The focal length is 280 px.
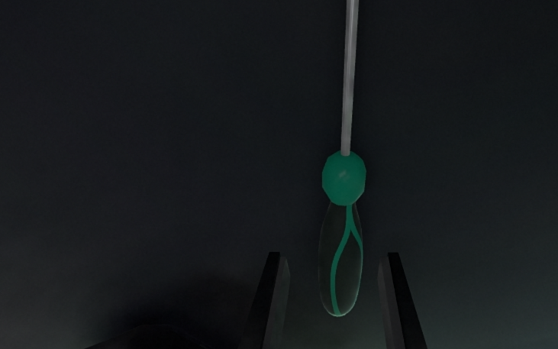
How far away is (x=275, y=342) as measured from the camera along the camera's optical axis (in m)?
0.09

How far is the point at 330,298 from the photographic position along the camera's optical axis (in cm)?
12.5

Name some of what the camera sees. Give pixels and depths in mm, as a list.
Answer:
- screwdriver (335, 183): 94 mm

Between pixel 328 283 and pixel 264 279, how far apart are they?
35mm

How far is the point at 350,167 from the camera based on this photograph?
9.2 cm

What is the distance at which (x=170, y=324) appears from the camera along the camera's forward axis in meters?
0.20

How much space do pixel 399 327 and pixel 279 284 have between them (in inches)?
1.63

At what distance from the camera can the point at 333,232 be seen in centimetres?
10.7

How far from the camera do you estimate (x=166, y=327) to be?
178 millimetres

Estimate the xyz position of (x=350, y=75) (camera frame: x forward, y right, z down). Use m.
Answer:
(0.081, 0.023, -0.028)

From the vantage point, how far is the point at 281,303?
0.321ft

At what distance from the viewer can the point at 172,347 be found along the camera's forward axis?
0.566ft

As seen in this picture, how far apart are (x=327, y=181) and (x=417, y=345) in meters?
0.06

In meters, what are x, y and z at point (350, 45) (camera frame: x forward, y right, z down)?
(0.077, 0.022, -0.035)
